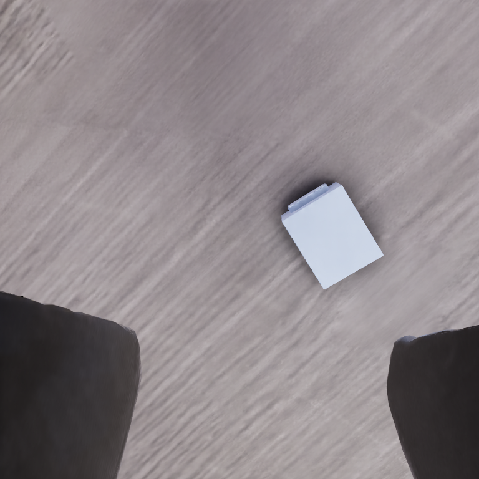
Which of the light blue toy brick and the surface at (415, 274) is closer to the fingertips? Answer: light blue toy brick
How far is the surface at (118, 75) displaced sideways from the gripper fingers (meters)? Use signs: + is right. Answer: -0.041
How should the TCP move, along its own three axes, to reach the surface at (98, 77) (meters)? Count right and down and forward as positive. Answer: (-0.048, -0.020, 0.098)
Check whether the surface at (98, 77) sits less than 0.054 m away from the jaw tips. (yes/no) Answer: No.
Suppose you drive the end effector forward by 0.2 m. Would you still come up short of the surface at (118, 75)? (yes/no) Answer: No.
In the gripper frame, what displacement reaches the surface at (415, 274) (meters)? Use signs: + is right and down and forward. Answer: (0.053, 0.037, 0.073)
